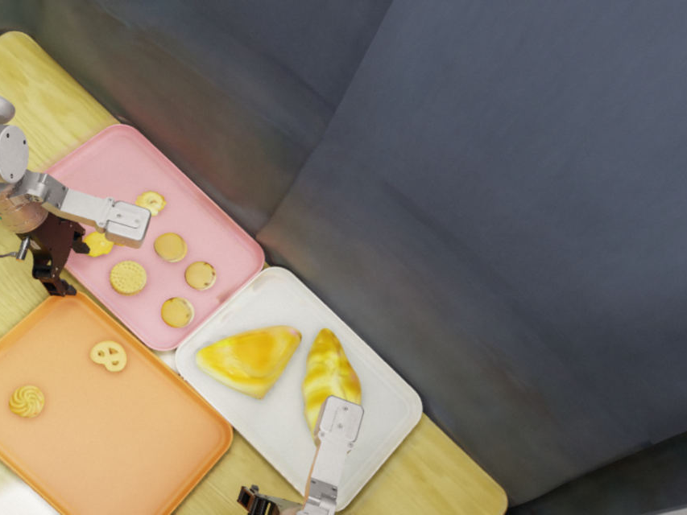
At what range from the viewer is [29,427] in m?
1.07

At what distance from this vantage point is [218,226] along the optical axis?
1.25 metres

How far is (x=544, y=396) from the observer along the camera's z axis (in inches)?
39.12

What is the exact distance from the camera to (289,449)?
114.3cm

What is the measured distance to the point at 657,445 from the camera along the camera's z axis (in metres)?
0.95

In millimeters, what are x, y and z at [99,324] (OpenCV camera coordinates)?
(-319, 88, 1143)

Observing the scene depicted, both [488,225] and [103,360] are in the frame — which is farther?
[103,360]

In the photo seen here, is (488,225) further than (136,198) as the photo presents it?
No

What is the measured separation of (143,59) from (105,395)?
1.409 ft

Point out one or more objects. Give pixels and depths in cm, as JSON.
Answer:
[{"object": "swirl cookie", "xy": [22, 397], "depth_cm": 106.9}, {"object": "golden triangular pastry", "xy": [231, 356], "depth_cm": 113.3}, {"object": "orange tray", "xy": [109, 464], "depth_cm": 107.5}, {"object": "pink tray", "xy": [88, 168], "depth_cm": 123.0}, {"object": "brown round cookie", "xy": [170, 246], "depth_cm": 120.6}, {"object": "yellow textured round cookie", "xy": [123, 272], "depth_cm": 116.8}]

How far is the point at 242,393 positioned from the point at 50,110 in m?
0.49

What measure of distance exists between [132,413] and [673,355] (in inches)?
26.19

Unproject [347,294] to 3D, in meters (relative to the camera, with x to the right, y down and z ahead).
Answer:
(0.006, 0.051, 1.172)

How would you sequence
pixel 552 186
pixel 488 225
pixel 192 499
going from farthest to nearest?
pixel 192 499, pixel 488 225, pixel 552 186

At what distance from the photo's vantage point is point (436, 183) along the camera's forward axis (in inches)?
33.59

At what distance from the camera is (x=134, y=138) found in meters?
1.26

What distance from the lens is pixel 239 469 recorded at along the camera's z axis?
111.8 cm

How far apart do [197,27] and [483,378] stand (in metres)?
0.54
